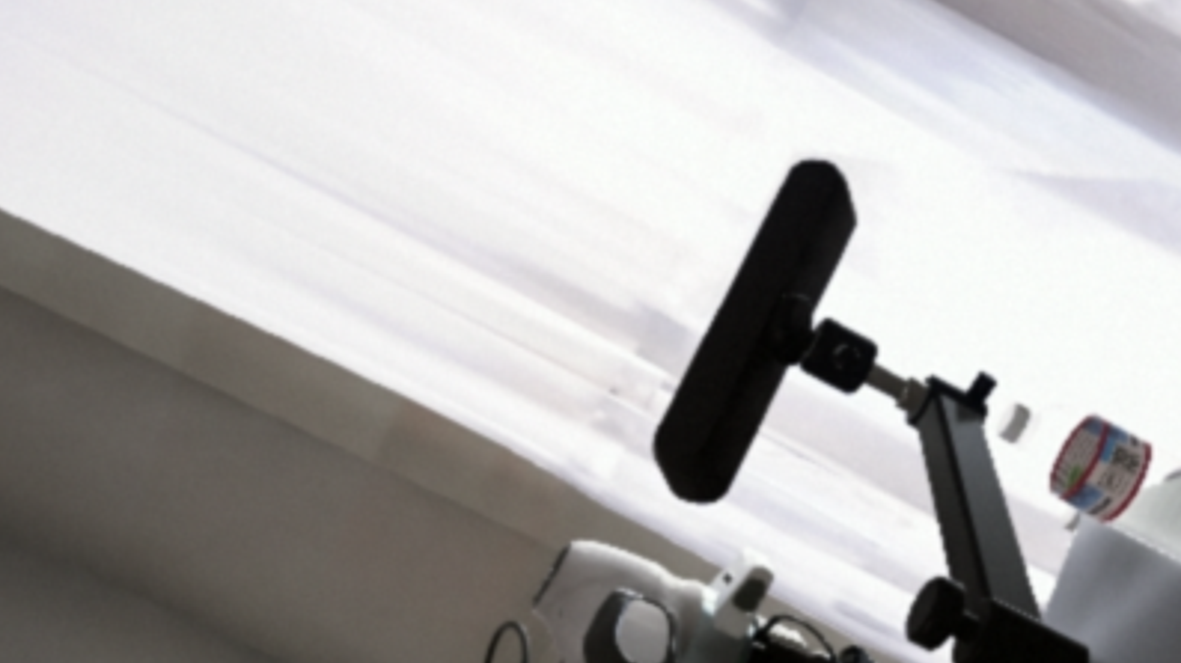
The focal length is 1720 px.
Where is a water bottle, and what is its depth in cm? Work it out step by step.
Pixel: (1081, 465)
Endpoints: (1115, 528), (1159, 446)
Size in pixels = √((1159 - 1115)² + (528 - 446)²) = 93 px
True size ≈ 6.3 cm
Distance from the camera = focal length × true size / size in pixels = 1720 × 6.3 / 93 = 116.5 cm
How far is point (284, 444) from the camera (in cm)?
217.0
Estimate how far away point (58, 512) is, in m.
2.371
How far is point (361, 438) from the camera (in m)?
2.075
